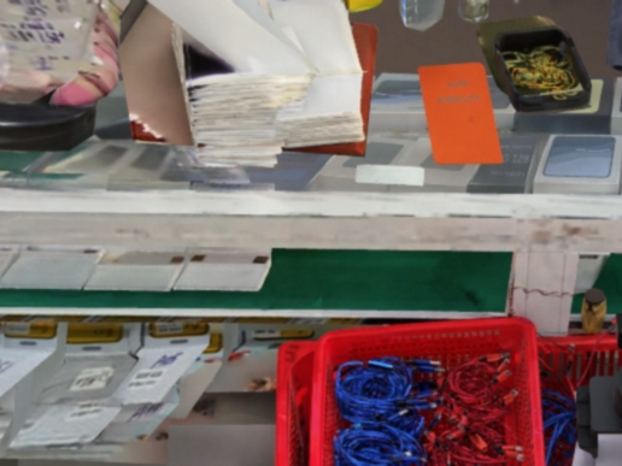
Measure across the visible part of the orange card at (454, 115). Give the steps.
Physical size ≈ 7.3 cm
Opposite edges: (426, 121), (492, 109)
Size in the image = √((492 - 426)² + (121 - 109)²) = 67 px
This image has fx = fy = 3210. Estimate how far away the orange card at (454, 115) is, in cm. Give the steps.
Depth = focal length × physical size / size in the image = 3210 × 7.3 / 67 = 349.7 cm
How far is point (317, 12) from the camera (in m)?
3.404
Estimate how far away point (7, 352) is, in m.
3.524
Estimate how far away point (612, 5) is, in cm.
353.2
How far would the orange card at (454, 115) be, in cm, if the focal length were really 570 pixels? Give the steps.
Depth = focal length × physical size / size in the image = 570 × 7.3 / 67 = 62.1 cm
